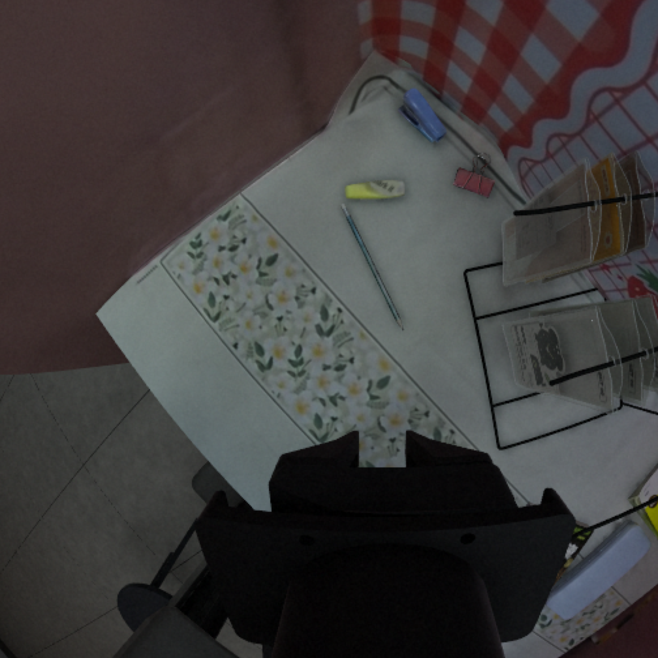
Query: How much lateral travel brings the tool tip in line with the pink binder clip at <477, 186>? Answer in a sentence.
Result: The horizontal offset in the image from the tool tip to the pink binder clip at <477, 186> is 5.4 inches to the right.
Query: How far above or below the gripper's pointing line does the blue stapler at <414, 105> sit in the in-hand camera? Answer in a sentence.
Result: In the eye-in-hand camera, the up/down gap between the gripper's aim and the blue stapler at <414, 105> is 11.4 inches up.
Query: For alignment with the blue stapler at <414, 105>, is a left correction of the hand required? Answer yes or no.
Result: no
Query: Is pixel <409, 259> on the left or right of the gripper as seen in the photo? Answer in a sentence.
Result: With the gripper as reference, pixel <409, 259> sits to the right.
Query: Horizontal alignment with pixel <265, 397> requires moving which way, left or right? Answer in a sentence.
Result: In the photo, pixel <265, 397> is found to the left of the gripper.
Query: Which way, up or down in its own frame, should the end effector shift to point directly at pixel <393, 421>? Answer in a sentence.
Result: To aim directly at pixel <393, 421>, the end effector must shift, in its own frame, down.
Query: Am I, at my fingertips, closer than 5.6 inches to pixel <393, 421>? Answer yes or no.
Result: no
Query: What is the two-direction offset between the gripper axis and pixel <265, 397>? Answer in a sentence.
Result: To line the gripper up with pixel <265, 397> in its own frame, it should move 6.1 inches to the left and 4.3 inches down.
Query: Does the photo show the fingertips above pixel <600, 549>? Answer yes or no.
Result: Yes.
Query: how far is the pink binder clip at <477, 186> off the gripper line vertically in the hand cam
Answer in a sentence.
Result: Viewed through the wrist-mounted camera, the pink binder clip at <477, 186> is displaced vertically from the gripper's boresight by 7.1 inches up.
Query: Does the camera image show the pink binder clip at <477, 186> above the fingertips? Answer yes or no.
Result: Yes.
